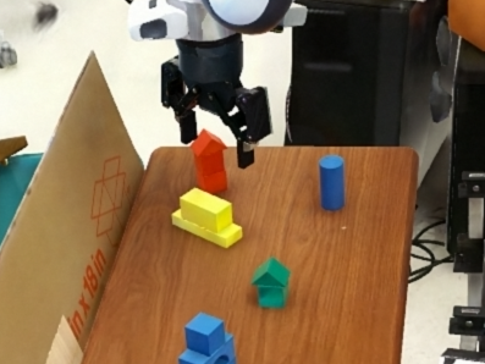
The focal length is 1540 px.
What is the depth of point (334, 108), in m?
2.950
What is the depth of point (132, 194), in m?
2.002
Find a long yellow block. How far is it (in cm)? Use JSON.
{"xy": [225, 237], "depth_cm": 184.0}
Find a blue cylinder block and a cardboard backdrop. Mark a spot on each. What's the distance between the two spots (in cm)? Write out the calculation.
Blue cylinder block: at (335, 194), depth ≈ 186.7 cm
Cardboard backdrop: at (60, 219), depth ≈ 178.1 cm
Difference across the image ≈ 33.2 cm
Depth difference = 186.7 − 178.1 = 8.6 cm
Total distance = √(difference across the image² + depth difference²) = √(33.2² + 8.6²) = 34.3 cm
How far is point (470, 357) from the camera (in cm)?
158.9
